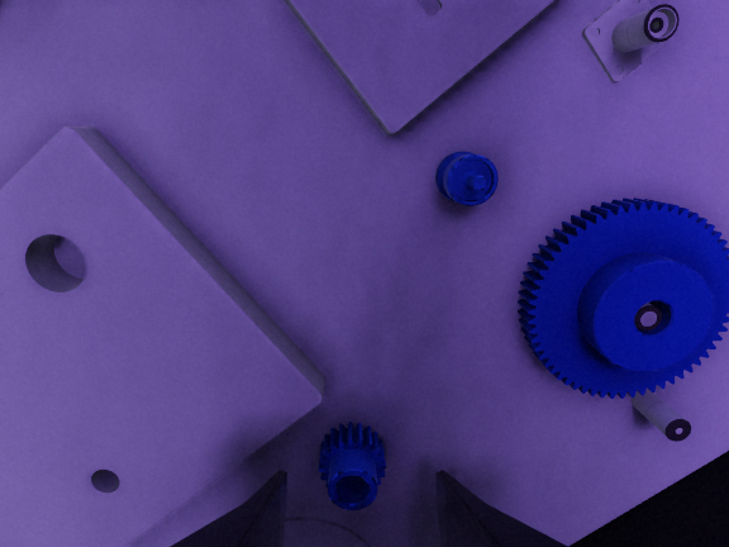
Question: How far off is the small blue cylinder at (x=462, y=177) from whoever took this picture (inches)? Tell me briefly.
Answer: About 5.1 inches.

Question: How far off is the surface at (x=638, y=233) from whoever took this picture (inches)? Tell me briefly.
Answer: About 5.5 inches.

Question: How far off is the surface at (x=249, y=176) from whoever took this picture (inches)? Tell me briefly.
Answer: About 5.5 inches.

Question: How far off is the surface at (x=120, y=532) from whoever took this picture (inches)? Tell me briefly.
Answer: About 6.2 inches.

Question: How far off is the surface at (x=447, y=310) from whoever took this picture (inches)? Tell me briefly.
Answer: About 6.1 inches.

